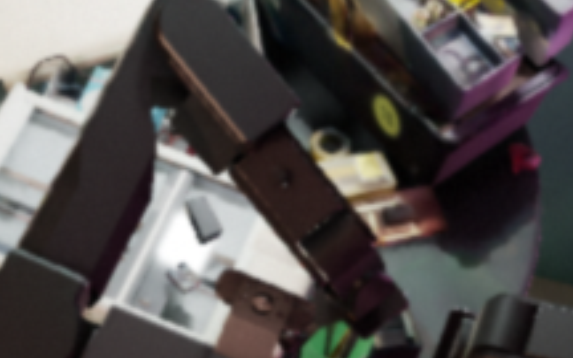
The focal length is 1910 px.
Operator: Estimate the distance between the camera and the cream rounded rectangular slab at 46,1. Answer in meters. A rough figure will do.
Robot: 2.5 m.
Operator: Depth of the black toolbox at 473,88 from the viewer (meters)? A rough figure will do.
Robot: 2.4 m.
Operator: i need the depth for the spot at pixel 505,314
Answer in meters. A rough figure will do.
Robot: 1.9 m.
